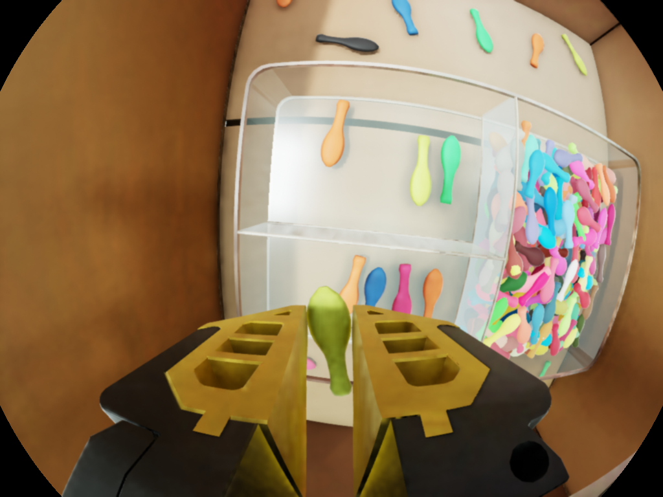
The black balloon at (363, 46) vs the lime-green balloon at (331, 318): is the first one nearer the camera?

No.

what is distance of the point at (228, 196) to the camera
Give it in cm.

About 18 cm.

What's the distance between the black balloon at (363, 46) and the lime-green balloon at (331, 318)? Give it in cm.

About 18 cm.

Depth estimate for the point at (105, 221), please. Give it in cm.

About 9 cm.

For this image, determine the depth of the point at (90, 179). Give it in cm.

About 7 cm.

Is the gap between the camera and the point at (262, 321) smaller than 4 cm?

No.

